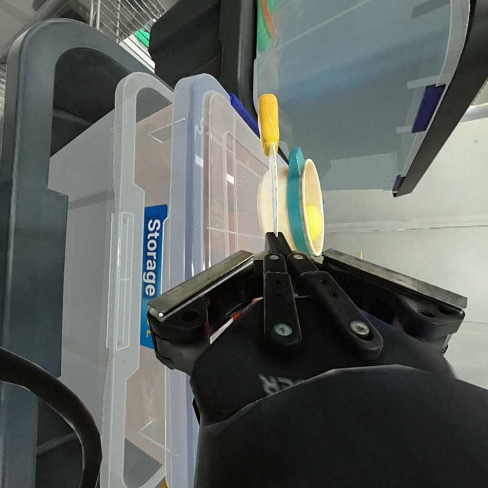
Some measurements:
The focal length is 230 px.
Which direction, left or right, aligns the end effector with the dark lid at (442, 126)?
right
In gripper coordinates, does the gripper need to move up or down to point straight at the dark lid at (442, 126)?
up
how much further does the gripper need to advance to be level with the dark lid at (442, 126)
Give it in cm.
approximately 23.0 cm
